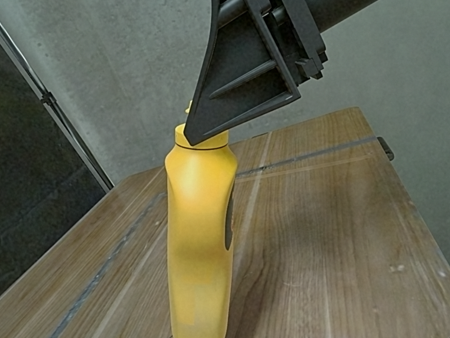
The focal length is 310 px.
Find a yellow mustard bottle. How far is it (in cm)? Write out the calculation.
Location: (192, 257)
Opposite edges: (167, 246), (233, 247)
Span in pixels = sqrt((233 - 167)^2 + (247 - 246)^2) = 66 px
Actual span: about 5.1 cm
Distance = focal length * actual span / span in pixels = 310 * 5.1 / 66 = 24.0 cm
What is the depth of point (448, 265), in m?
0.284
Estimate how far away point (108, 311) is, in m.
0.433
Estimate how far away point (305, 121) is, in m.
0.795
